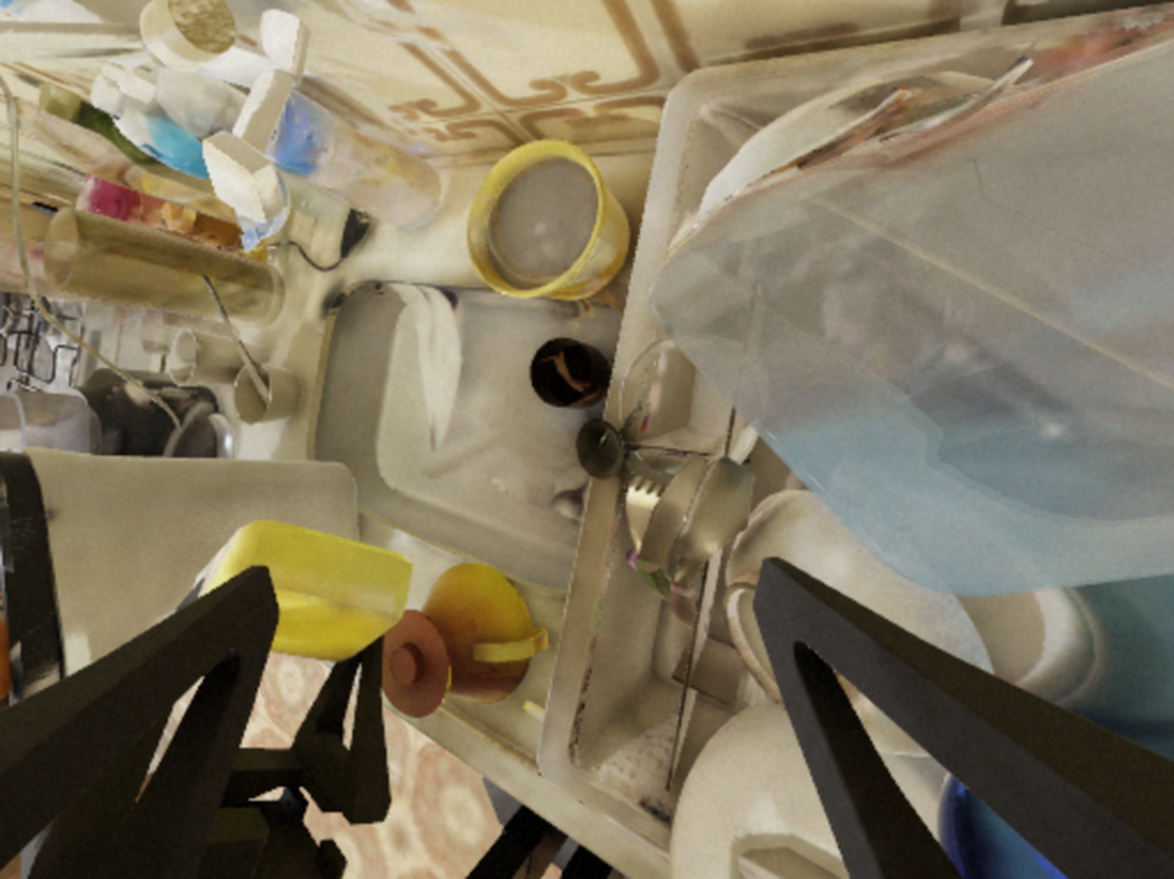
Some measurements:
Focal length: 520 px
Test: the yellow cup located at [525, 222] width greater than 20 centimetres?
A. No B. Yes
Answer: A
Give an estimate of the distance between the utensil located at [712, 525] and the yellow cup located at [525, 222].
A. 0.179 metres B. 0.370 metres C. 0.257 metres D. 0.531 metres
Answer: C
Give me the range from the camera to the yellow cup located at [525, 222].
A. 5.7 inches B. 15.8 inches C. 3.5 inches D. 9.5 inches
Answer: B
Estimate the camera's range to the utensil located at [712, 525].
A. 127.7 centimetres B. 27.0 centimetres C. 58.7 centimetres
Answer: B
